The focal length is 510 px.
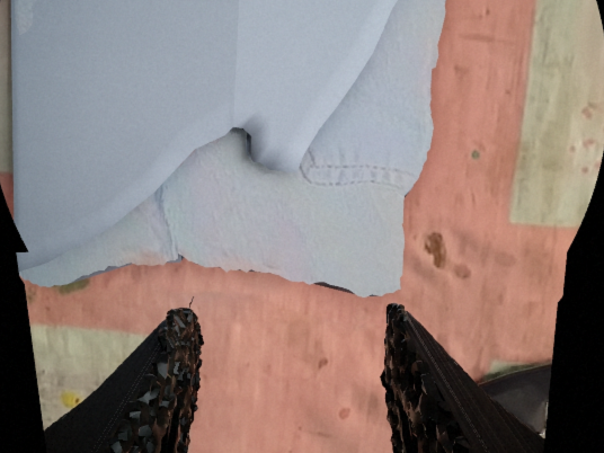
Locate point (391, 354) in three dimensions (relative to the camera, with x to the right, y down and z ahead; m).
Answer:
(0.018, 0.026, 0.105)

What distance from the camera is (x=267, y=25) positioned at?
208 millimetres

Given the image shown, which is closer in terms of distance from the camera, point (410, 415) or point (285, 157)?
point (410, 415)

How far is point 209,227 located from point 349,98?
0.267 feet

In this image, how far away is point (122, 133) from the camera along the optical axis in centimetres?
21.6

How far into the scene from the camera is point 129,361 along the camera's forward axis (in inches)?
3.41

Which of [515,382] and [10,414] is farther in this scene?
[515,382]

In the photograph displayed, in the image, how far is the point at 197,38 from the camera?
209 millimetres

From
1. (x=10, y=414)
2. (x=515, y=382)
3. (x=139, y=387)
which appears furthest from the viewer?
(x=515, y=382)

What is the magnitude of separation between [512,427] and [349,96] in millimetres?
170

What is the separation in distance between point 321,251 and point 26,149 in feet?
0.440

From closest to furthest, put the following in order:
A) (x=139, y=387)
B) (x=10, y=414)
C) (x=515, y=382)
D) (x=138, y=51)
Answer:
1. (x=10, y=414)
2. (x=139, y=387)
3. (x=138, y=51)
4. (x=515, y=382)

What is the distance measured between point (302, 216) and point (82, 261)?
0.099 meters

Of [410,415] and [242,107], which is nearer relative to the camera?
[410,415]

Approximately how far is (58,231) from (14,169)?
0.033 m

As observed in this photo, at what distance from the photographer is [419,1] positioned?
213 mm

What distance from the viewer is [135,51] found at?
21.2cm

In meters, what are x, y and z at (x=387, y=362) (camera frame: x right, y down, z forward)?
(0.018, 0.029, 0.110)

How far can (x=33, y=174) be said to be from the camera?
220 millimetres

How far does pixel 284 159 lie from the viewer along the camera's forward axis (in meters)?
0.215

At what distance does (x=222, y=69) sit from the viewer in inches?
8.27

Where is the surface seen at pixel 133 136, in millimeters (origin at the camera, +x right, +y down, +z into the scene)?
(-71, -37, 216)
